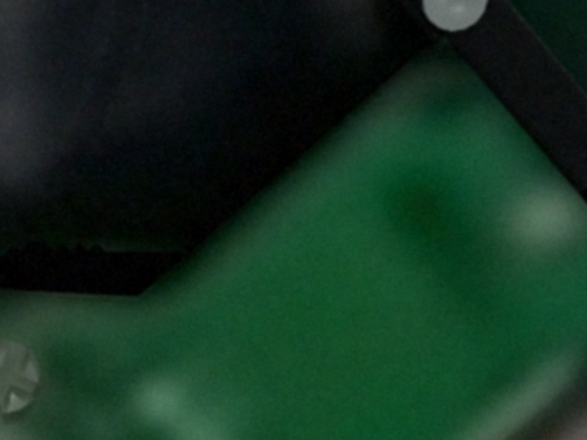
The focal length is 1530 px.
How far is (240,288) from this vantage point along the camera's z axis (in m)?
0.124

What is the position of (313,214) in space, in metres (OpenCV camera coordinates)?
(0.002, 0.000, 0.124)

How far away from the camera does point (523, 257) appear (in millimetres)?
129

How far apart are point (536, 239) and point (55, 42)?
0.139 feet

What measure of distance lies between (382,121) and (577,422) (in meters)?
0.032

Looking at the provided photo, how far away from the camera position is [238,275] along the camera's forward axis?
0.124 m

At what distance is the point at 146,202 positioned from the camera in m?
0.127

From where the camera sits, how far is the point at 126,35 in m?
0.122

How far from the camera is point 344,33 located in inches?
4.99

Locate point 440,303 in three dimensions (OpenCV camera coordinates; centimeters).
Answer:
(1.2, 0.7, 12.8)

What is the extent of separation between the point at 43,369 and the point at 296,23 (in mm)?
35

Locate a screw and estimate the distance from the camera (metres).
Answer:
(10, 374), 0.121 metres

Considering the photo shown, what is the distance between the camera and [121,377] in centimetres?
12.4

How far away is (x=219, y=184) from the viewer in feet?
0.420
